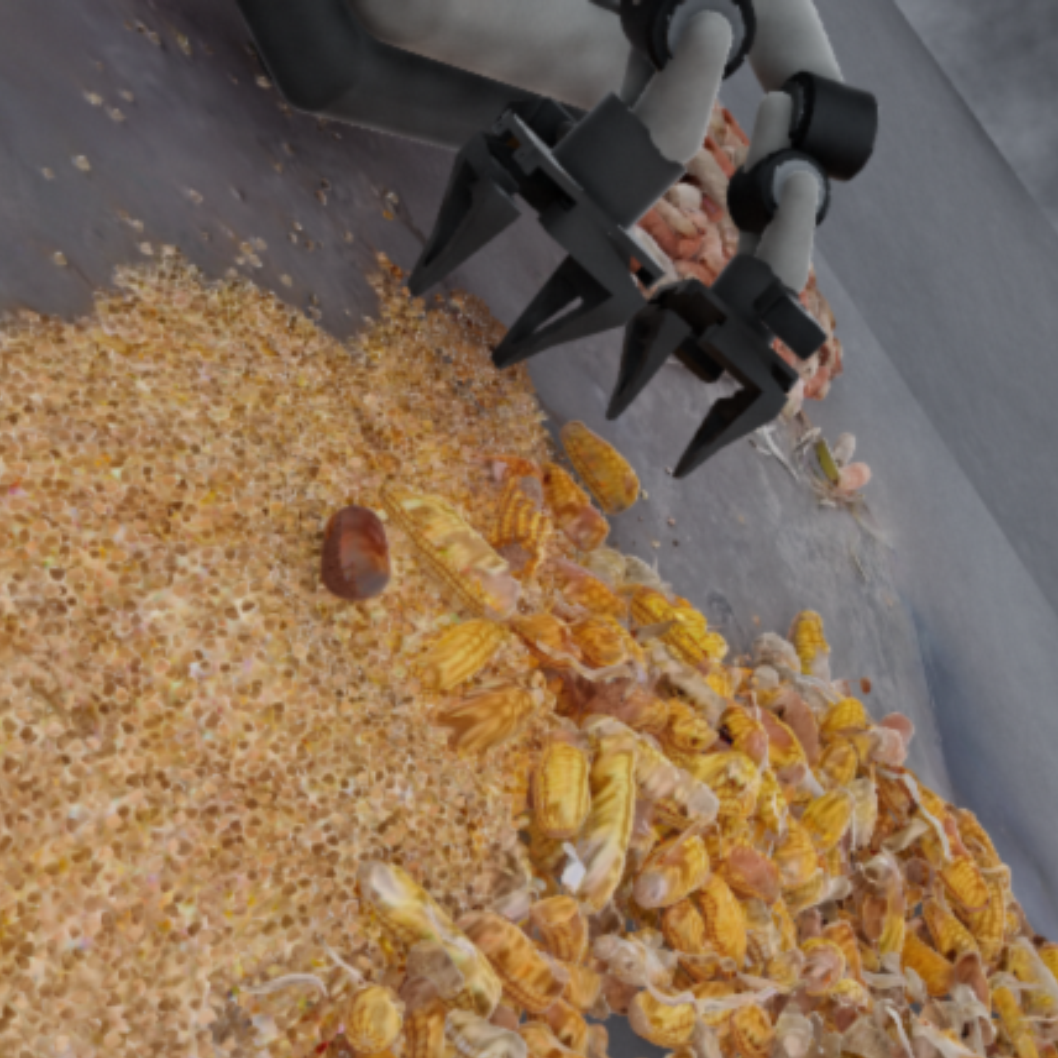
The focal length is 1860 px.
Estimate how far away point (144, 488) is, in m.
0.93
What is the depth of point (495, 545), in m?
1.19
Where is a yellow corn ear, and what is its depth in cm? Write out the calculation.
Pixel: (473, 569)
Edge pixels: (389, 487), (514, 611)
Apparent size = √((514 - 389)² + (611 - 487)²) = 176 px
True size ≈ 10.7 cm
Depth = focal length · true size / apparent size = 1860 · 10.7 / 176 = 113.1 cm
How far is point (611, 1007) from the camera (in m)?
1.12
